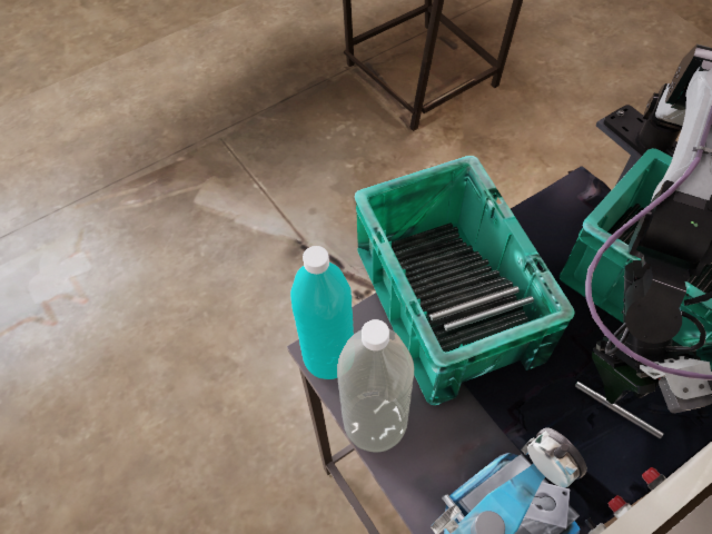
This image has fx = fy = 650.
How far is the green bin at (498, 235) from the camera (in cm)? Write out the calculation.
Actual size ≈ 32.3 cm
Edge pixels: (416, 172), (505, 365)
Size in pixels = sqrt((505 - 416)^2 + (365 - 172)^2) = 213 px
Depth = focal length * actual size / size in pixels = 650 * 32.3 / 213 = 98.6 cm
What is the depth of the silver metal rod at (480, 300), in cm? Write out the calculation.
Actual size ≈ 13.6 cm
Edge pixels: (430, 317), (518, 288)
Size in pixels = sqrt((518 - 430)^2 + (317 - 288)^2) = 93 px
Depth = focal length * actual size / size in pixels = 650 * 13.6 / 93 = 95.1 cm
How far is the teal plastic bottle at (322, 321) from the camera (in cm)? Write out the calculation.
Actual size ≈ 7.7 cm
Edge pixels: (295, 325), (352, 318)
Size in pixels = sqrt((352 - 295)^2 + (325 - 318)^2) = 57 px
Depth = focal length * actual size / size in pixels = 650 * 7.7 / 57 = 87.8 cm
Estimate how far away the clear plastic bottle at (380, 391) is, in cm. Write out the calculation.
Actual size ≈ 8.7 cm
Edge pixels: (339, 391), (411, 391)
Size in pixels = 411 - 339 = 72 px
Depth = focal length * actual size / size in pixels = 650 * 8.7 / 72 = 78.5 cm
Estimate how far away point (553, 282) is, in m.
0.907
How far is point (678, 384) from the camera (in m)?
0.728
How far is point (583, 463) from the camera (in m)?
0.640
